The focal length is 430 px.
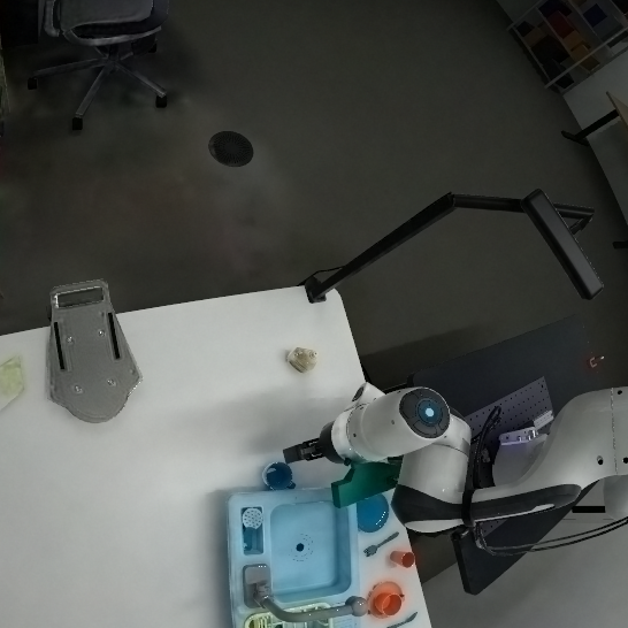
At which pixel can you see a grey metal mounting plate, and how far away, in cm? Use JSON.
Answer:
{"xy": [77, 336], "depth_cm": 74.0}

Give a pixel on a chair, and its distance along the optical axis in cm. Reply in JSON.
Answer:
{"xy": [112, 1], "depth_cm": 116.1}

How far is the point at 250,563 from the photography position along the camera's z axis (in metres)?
0.68

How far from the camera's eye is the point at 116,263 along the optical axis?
147.4cm

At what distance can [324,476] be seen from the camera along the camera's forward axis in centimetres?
89.6

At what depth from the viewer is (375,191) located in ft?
7.08

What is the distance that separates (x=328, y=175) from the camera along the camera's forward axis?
204.9 centimetres

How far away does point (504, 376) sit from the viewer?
1082 mm

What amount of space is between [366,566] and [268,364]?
0.52m

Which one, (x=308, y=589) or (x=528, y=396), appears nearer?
(x=308, y=589)

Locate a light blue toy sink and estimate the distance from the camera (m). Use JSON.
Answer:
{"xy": [300, 567], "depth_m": 0.768}

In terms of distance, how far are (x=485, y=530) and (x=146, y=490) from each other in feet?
2.56

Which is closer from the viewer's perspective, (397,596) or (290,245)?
(397,596)

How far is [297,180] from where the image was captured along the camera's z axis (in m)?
1.96

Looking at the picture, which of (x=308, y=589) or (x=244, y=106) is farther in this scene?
(x=244, y=106)

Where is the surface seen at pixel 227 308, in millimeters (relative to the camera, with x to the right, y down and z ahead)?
(-188, -12, 917)

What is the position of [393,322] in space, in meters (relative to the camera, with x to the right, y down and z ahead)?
(0.367, 0.038, 1.948)

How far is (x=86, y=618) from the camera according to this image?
23.18 inches

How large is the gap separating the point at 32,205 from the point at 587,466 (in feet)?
5.94

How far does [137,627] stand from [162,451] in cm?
36.9
